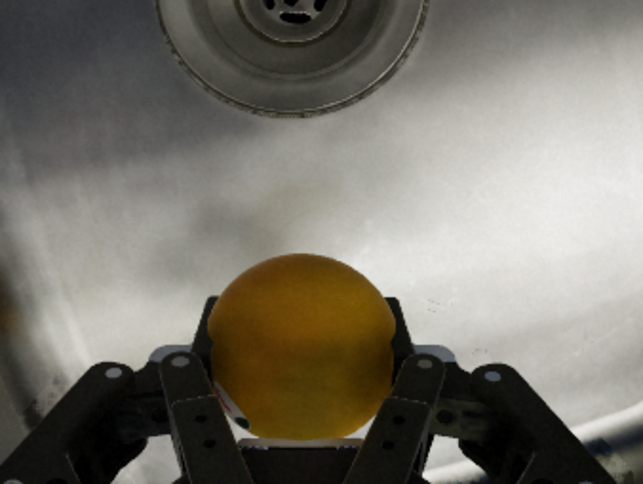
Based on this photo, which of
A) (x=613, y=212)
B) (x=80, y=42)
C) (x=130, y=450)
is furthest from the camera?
(x=613, y=212)

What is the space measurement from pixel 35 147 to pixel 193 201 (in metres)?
0.075

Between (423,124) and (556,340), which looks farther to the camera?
(556,340)

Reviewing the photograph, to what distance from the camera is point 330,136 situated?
245 mm

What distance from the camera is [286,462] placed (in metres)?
0.130

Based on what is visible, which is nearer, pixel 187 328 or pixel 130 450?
pixel 130 450

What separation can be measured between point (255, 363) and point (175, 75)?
5.23 inches

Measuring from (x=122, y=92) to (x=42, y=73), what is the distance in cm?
3.8

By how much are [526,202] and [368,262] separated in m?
0.075

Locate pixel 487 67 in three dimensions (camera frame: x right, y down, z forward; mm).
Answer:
(70, -72, 236)

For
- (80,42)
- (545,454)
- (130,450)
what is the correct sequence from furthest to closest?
(80,42) > (130,450) > (545,454)

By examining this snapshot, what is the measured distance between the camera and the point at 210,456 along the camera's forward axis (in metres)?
0.121

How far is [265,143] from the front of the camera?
0.245 meters

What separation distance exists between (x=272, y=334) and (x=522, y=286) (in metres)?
0.145

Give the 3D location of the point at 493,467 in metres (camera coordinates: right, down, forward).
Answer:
(0.047, 0.063, 0.152)

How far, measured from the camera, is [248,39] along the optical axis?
0.864 ft

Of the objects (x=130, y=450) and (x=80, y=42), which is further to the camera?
(x=80, y=42)

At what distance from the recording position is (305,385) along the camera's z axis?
162 mm

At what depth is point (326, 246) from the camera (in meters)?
0.257

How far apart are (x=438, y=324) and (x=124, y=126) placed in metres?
0.164

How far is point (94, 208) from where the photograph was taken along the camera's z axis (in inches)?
9.78

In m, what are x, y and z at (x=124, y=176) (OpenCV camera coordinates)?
(-0.085, -0.027, 0.246)

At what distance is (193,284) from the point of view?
260 millimetres
